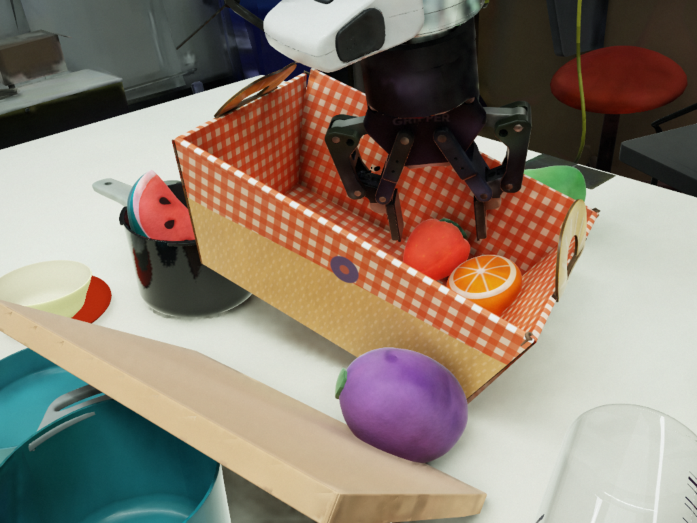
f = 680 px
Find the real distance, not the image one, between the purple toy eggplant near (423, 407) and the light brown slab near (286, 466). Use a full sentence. The actual distance between the purple toy eggplant near (423, 407) and the light brown slab near (286, 466) is close to 14.1 cm.
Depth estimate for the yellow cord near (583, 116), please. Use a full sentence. The camera depth at the yellow cord near (583, 116) is 155.4 cm.
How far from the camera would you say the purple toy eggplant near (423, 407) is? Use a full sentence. The depth of the purple toy eggplant near (423, 407) is 38.6 cm.
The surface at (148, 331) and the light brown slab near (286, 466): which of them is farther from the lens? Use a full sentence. Of the pair the surface at (148, 331) and the light brown slab near (286, 466), the one farther out is the surface at (148, 331).
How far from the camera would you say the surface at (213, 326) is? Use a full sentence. From the lens, the surface at (213, 326) is about 57.3 cm away.
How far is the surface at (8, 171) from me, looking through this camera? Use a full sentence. The z-distance from the camera to the surface at (8, 171) is 91.9 cm.
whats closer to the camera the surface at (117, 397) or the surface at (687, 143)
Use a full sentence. Out of the surface at (117, 397) and the surface at (687, 143), closest to the camera is the surface at (117, 397).
